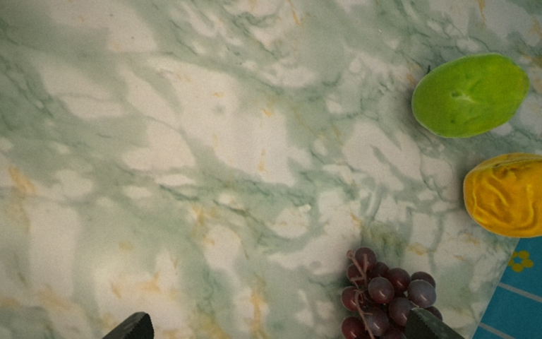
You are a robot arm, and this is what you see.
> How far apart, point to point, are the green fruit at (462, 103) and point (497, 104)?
Approx. 21 mm.
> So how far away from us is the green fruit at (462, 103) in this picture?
Approx. 185 mm.
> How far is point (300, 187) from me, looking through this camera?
Approx. 210 mm.
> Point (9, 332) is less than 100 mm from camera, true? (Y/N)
N.
